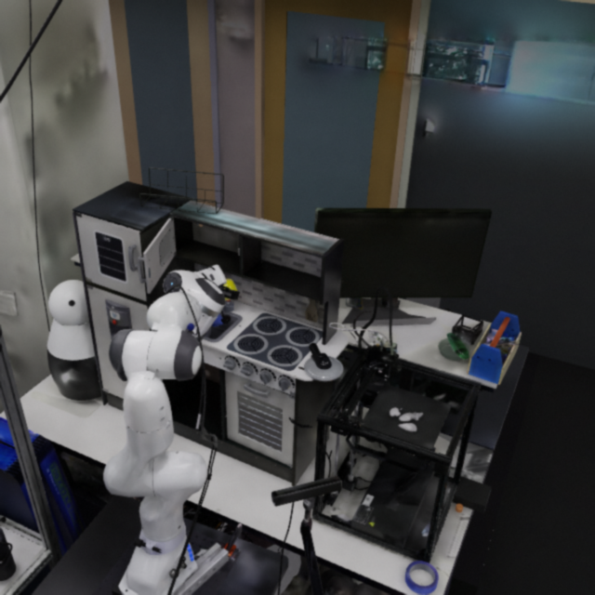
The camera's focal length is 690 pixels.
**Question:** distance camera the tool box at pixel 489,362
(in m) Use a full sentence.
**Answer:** The tool box at pixel 489,362 sits 2.27 meters from the camera.

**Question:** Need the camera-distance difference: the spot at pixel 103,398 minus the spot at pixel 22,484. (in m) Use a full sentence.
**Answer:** From the camera, the spot at pixel 103,398 is more distant than the spot at pixel 22,484 by 0.45 meters.

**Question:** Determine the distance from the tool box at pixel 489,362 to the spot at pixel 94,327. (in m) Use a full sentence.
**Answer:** The distance from the tool box at pixel 489,362 to the spot at pixel 94,327 is 1.46 meters.

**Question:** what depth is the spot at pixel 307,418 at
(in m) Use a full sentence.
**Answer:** The camera sees the spot at pixel 307,418 at a depth of 2.42 meters.

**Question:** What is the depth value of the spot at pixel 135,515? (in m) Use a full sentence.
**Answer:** The camera sees the spot at pixel 135,515 at a depth of 2.12 meters.

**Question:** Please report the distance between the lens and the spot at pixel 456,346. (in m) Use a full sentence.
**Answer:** The spot at pixel 456,346 appears at a camera distance of 2.39 meters.

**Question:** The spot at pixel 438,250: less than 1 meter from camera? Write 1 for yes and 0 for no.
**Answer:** 0

